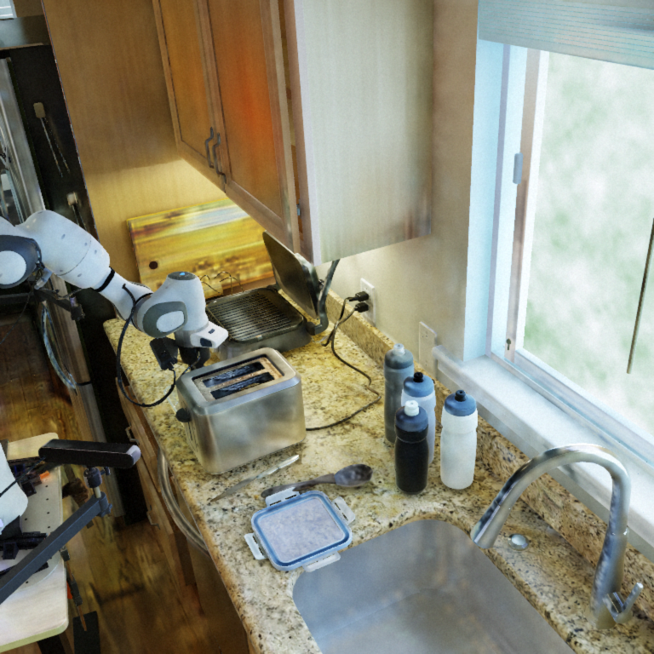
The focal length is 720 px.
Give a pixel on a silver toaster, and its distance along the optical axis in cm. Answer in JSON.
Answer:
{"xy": [212, 418], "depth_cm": 156.0}

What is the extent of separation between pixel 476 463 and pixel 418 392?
25.0 centimetres

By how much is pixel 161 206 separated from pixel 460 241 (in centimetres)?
112.5

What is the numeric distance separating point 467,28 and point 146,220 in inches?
49.70

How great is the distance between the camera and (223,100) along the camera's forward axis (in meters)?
1.678

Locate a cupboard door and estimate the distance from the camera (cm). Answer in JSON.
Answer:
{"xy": [258, 89], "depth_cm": 145.8}

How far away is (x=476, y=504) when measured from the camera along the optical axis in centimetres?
153.0

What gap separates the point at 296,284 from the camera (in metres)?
2.116

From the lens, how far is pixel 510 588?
4.700 feet

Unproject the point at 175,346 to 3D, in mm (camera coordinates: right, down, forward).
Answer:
(-370, 47, 1753)

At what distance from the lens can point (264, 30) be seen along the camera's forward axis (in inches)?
52.02

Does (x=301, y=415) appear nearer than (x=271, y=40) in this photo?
No

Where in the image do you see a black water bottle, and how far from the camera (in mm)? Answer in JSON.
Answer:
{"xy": [412, 454], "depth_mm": 1498}

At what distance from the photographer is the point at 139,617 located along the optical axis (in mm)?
2425

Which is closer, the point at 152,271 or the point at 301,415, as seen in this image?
the point at 301,415

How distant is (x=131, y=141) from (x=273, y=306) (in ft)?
2.140

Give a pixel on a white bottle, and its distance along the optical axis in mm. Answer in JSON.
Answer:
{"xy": [460, 477], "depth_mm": 1548}

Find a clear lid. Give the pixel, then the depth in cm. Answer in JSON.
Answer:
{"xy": [322, 534], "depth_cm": 147.7}

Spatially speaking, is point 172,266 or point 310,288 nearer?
point 310,288

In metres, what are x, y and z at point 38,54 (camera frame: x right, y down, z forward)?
(-0.785, -0.744, 1.954)

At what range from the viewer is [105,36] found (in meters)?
1.995

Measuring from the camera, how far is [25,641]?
4.638 feet
